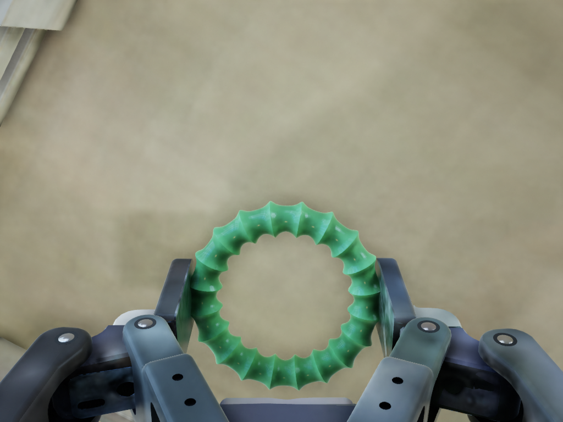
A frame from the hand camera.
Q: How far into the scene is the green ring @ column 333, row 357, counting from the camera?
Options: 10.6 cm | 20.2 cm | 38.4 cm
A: 20.2 cm
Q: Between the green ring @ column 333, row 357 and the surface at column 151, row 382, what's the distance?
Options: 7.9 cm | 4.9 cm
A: 7.9 cm
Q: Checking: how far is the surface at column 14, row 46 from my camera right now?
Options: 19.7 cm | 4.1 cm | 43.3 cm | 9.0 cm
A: 19.7 cm
